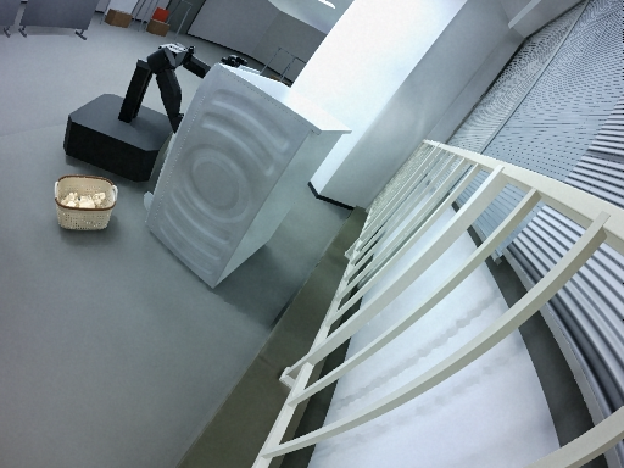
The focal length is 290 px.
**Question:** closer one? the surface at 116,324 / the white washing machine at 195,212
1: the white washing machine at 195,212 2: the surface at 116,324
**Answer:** 2

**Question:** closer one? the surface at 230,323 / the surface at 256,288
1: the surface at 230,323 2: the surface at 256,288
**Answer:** 1

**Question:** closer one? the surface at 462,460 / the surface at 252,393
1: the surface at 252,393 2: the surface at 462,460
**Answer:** 2

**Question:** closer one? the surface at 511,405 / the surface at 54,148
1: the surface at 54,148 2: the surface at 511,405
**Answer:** 2

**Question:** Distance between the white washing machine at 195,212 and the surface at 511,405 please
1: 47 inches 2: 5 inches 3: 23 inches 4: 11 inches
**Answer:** 1

